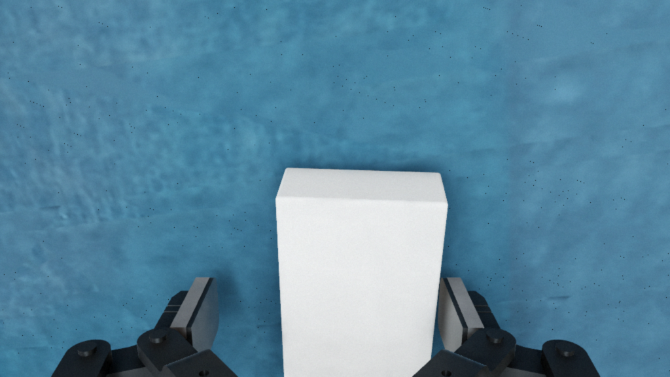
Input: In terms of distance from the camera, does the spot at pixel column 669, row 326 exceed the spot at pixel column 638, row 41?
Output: yep
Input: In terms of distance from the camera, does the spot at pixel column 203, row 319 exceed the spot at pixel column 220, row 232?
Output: nope
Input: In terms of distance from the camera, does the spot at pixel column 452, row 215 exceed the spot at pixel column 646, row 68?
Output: yep
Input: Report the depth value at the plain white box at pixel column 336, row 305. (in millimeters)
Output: 200 millimeters
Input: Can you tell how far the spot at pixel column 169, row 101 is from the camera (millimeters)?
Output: 195 millimeters
